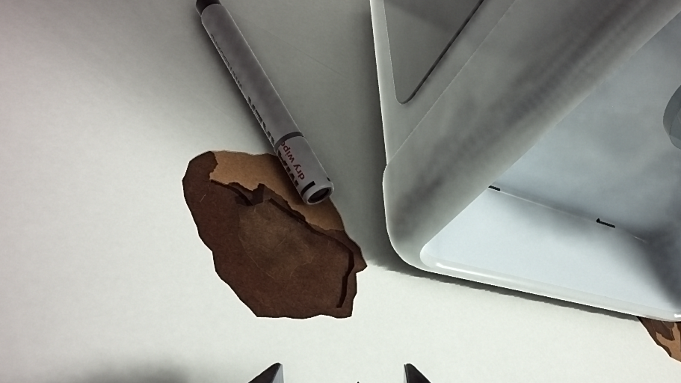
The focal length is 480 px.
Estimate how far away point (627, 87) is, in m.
0.224
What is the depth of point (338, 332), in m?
0.212
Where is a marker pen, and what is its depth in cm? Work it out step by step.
Location: (250, 71)
Edge pixels: (249, 105), (275, 89)
Size in pixels = sqrt((275 - 249)**2 + (105 - 89)**2) = 31 px
Actual size ~ 1.6 cm
Distance from the camera = focal length * actual size / size in pixels = 480 * 1.6 / 31 = 24.8 cm
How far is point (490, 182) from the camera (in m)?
0.181
